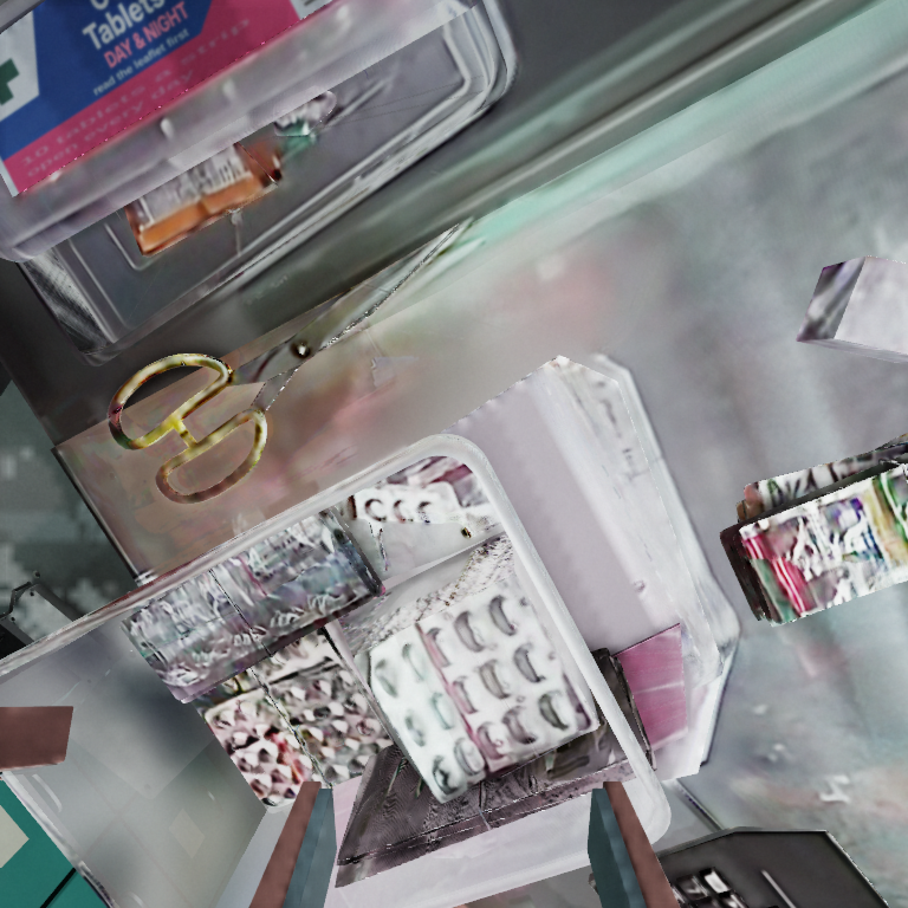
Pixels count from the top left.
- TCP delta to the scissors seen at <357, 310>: left: 47 mm, up: 129 mm, forward: 129 mm
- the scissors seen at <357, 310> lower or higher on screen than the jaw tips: higher
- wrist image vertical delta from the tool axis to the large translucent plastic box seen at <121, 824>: down: 93 mm
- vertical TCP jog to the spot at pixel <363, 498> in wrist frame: up: 41 mm
